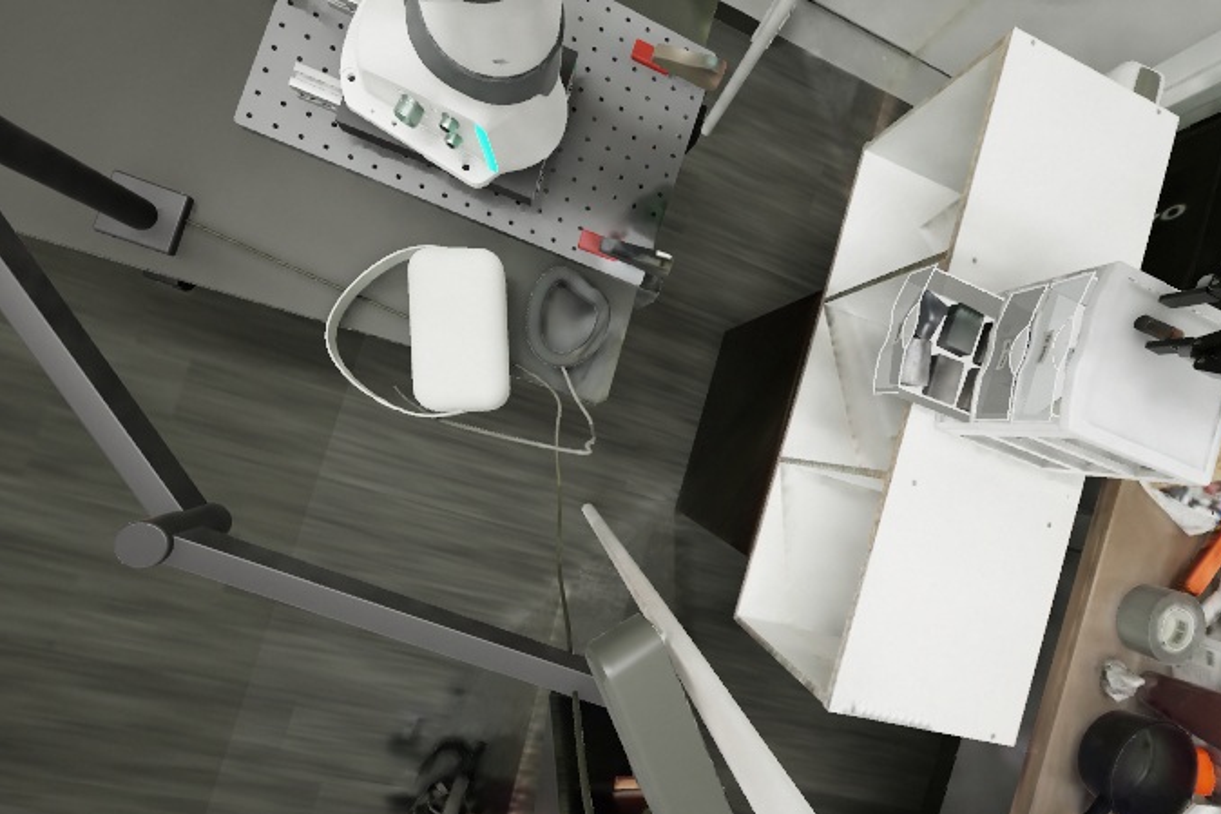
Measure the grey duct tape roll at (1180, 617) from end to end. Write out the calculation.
Real span ~ 11.2 cm
Opposite edges: (1152, 659), (1169, 589)
Apparent span = sqrt((1169 - 1152)**2 + (659 - 589)**2) = 72 px
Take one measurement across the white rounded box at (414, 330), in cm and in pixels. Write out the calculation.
Real span ~ 20.2 cm
Opposite edges: (326, 330), (507, 330)
Apparent span = 507 - 326 = 181 px
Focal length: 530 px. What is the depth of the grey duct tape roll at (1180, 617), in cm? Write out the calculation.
Distance = focal length * real span / apparent span = 530 * 11.2 / 72 = 82.4 cm
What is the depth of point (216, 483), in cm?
125.8
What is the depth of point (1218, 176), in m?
1.219
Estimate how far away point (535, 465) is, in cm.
141.2
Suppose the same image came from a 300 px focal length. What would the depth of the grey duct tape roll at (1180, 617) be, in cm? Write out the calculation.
Distance = focal length * real span / apparent span = 300 * 11.2 / 72 = 46.7 cm
